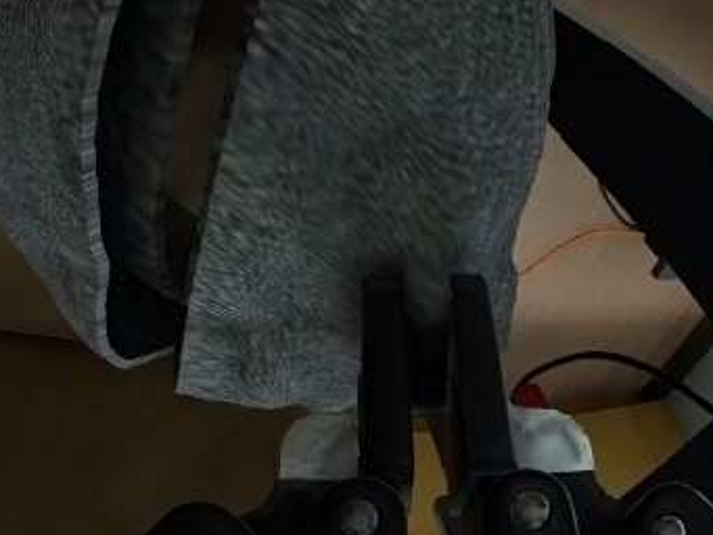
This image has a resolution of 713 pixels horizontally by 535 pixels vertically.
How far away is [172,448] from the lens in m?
0.350

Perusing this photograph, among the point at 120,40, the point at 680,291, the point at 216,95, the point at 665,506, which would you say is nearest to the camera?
the point at 665,506

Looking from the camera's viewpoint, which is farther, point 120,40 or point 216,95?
point 216,95

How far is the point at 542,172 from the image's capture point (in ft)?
3.084

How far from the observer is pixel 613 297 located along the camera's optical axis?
1.261 m

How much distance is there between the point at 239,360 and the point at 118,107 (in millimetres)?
71

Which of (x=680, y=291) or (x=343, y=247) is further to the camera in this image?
(x=680, y=291)

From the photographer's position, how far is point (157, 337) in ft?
0.603

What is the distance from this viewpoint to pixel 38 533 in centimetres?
27.2

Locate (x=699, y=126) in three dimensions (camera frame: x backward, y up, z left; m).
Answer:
(-0.233, 0.074, -0.181)

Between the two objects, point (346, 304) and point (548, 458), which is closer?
point (548, 458)

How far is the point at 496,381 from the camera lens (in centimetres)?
7.4

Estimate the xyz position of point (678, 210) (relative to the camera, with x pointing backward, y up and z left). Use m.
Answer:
(-0.250, 0.030, -0.175)

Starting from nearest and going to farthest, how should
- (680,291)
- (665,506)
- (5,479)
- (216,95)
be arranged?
1. (665,506)
2. (216,95)
3. (5,479)
4. (680,291)

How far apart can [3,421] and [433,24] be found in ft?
1.311

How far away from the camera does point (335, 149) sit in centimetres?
8.9

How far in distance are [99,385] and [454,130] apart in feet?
1.231

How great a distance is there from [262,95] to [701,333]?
1.788 meters

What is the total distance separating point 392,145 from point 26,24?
82mm

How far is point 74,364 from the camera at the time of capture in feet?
1.248

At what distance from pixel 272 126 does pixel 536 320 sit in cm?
126.6

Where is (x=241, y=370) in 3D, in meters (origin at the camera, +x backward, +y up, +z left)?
(-0.138, -0.028, 0.031)

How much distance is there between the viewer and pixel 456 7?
0.083 meters
